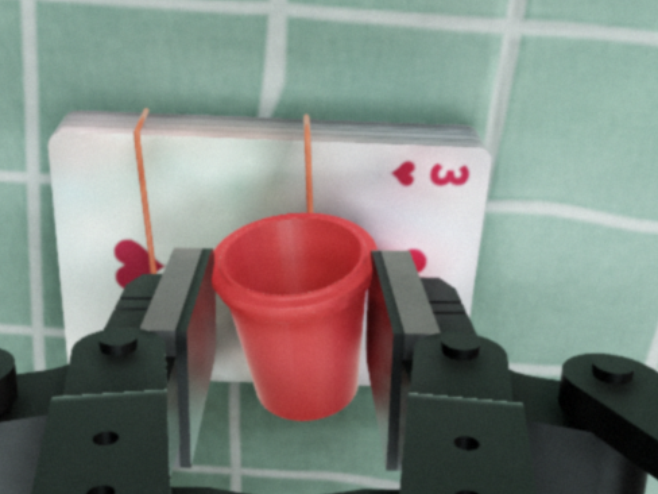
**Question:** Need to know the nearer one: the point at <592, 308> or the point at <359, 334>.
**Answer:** the point at <359, 334>

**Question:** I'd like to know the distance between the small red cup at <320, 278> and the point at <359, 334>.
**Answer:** 1.6 cm

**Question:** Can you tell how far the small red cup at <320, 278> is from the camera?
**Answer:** 17.4 cm

